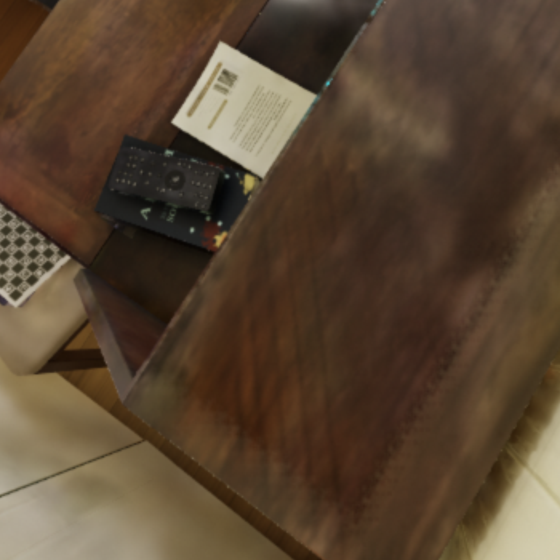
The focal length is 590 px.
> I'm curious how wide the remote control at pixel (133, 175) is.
59 millimeters
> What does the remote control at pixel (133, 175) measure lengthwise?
144 millimeters
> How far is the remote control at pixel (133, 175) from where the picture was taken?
740 millimeters
